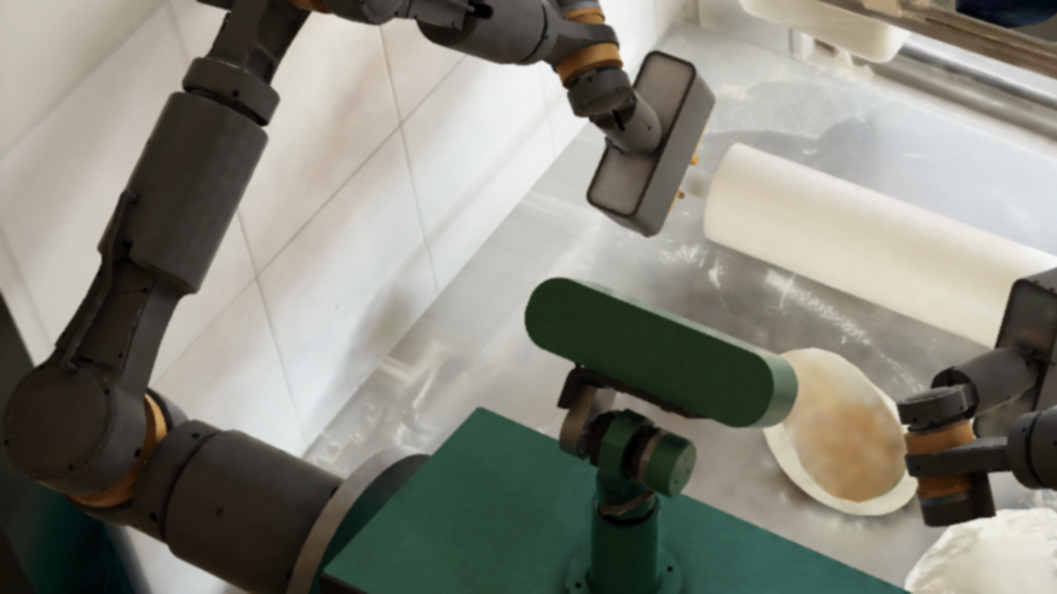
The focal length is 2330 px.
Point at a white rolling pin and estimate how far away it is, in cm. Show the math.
Location: (895, 272)
Edges: (848, 292), (883, 194)
Span in pixels = √((883 - 848)² + (292 - 194)²) = 104 px
Physical span ≈ 9.0 cm
Depth = focal length · physical span / span in pixels = 2330 · 9.0 / 104 = 201.6 cm
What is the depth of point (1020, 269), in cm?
195.0
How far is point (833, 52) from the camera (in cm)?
232.9
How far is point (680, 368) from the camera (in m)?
1.276
